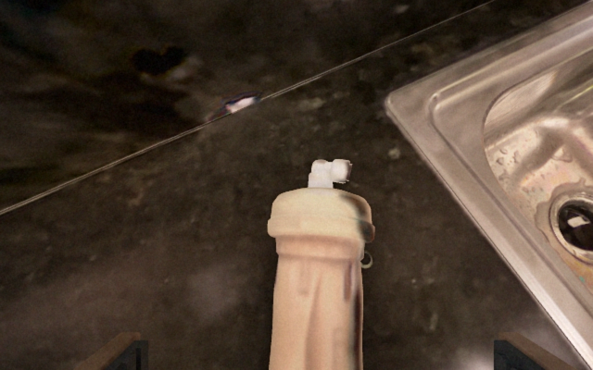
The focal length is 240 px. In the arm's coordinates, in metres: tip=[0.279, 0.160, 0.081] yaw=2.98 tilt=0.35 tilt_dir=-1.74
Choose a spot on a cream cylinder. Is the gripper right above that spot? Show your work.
Cream cylinder: at (326, 337)
Where the gripper would land: (307, 312)
Error right in the picture ≈ 0.008 m
Error up in the picture ≈ -0.010 m
Picture right, in the arm's axes = (cos(yaw), sin(yaw)) = (cos(2.98), sin(2.98)) = (-0.987, 0.161)
Picture up, in the arm's axes = (-sin(yaw), cos(yaw)) = (-0.161, -0.987)
Move = error right · picture right + error up · picture up = 0.008 · (-0.987, 0.161) + (-0.010) · (-0.161, -0.987) = (-0.006, 0.011) m
New position = tip + move = (0.279, 0.160) + (-0.006, 0.011) = (0.273, 0.171) m
Length of the move = √((-0.006)² + 0.011²) = 0.013 m
Lined up (within 0.02 m)? 0.013 < 0.02, so yes
